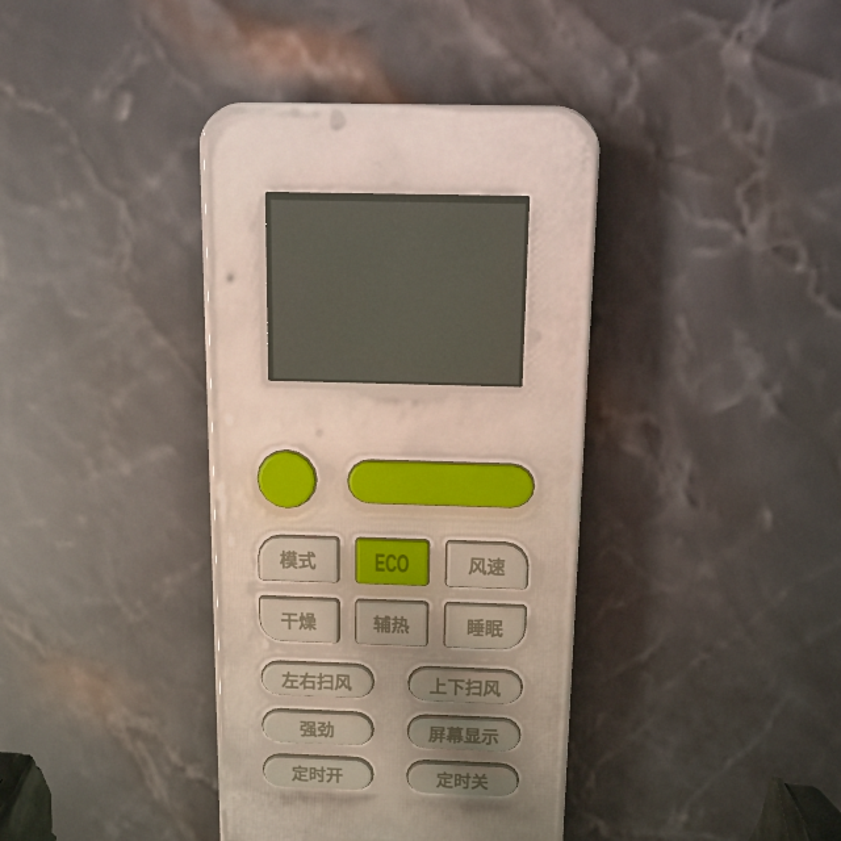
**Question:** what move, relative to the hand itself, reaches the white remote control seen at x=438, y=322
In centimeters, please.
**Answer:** Right by 0.3 cm, up by 3.2 cm, forward by 5.7 cm.

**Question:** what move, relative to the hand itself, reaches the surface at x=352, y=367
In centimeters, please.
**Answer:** Left by 1.0 cm, up by 2.6 cm, forward by 5.5 cm.

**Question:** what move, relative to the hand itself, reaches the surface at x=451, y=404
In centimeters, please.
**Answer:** Right by 0.5 cm, up by 2.1 cm, forward by 5.3 cm.

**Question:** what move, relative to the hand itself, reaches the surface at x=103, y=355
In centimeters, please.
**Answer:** Left by 5.3 cm, up by 1.8 cm, forward by 7.2 cm.

